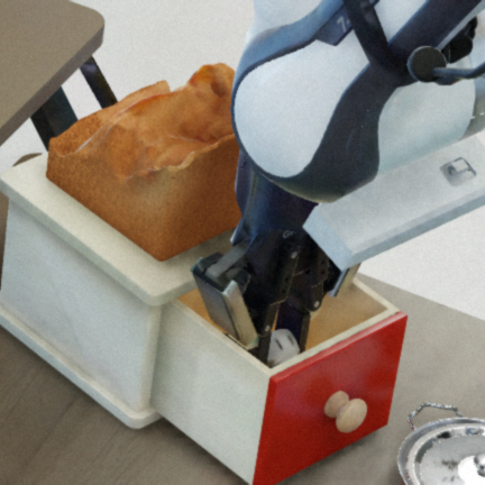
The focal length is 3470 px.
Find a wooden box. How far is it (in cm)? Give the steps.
Pixel: (87, 271)
Edge pixels: (4, 253), (388, 417)
Size in pixels = √((388 − 4)² + (417 − 253)²) = 418 px
Real size ≈ 26.6 cm
Depth = focal length × real size / size in pixels = 3470 × 26.6 / 418 = 220.8 cm
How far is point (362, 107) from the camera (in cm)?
184.2
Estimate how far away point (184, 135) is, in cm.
214.8
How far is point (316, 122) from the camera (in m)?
1.858
